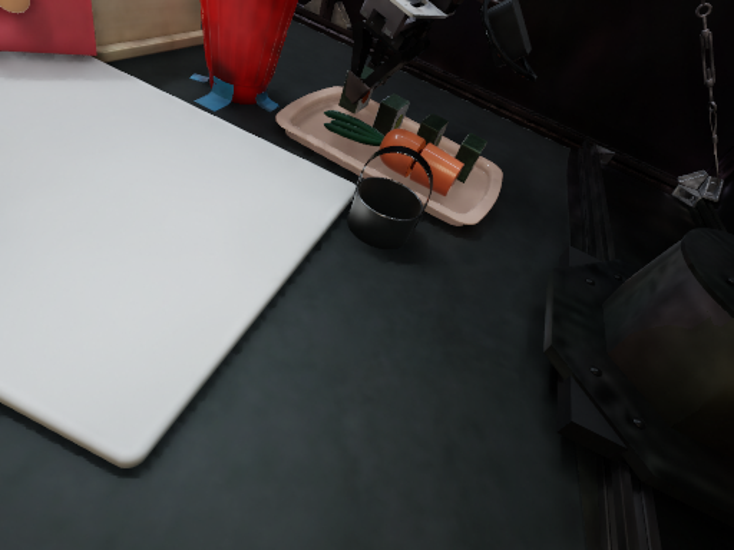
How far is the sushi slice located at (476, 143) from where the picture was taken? approximately 452 millimeters
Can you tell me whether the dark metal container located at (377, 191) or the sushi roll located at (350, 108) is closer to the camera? the dark metal container
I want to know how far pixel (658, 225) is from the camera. approximately 554 millimeters
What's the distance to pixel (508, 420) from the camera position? approximately 273 millimeters
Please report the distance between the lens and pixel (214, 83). approximately 435 millimeters
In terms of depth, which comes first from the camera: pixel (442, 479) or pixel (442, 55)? pixel (442, 479)
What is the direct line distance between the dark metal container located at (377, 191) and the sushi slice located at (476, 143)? approximately 142 millimeters
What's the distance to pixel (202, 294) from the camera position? approximately 258 millimeters
